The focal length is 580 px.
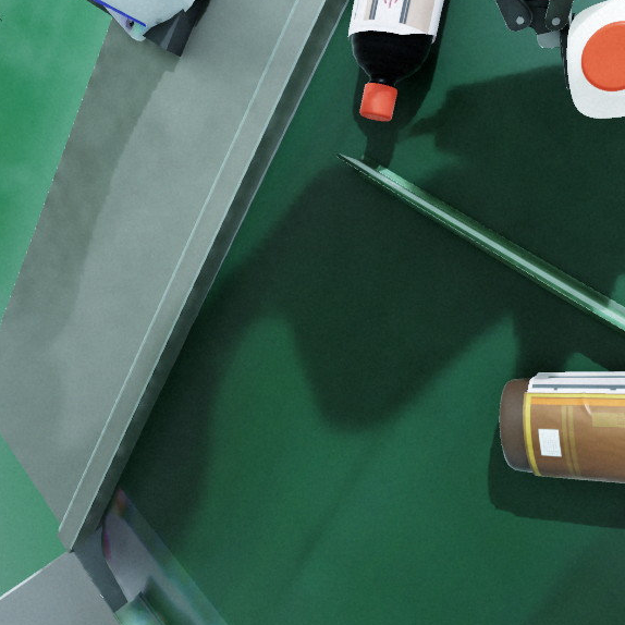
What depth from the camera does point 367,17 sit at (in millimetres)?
459

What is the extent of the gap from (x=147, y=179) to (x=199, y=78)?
0.451 feet

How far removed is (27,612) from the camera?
32.23 inches

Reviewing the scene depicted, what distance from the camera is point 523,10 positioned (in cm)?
30.4

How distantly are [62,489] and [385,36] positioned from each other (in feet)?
2.327

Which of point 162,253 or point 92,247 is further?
point 92,247

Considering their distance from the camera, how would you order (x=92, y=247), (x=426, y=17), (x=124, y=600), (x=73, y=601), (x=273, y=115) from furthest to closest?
(x=124, y=600), (x=73, y=601), (x=92, y=247), (x=273, y=115), (x=426, y=17)

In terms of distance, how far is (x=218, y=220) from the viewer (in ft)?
2.039

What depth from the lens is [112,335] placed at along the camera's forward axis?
0.746 meters

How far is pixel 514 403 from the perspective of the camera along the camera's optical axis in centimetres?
42.0

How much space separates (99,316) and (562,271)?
1.861 feet

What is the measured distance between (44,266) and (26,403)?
20.2 cm

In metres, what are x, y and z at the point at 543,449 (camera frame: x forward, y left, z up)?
(0.403, -0.161, -0.094)

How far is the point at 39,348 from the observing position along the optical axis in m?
0.838

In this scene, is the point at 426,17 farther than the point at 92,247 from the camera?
No

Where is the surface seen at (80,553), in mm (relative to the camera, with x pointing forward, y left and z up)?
(806, 313, -323)

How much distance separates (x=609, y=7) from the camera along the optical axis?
27.0cm
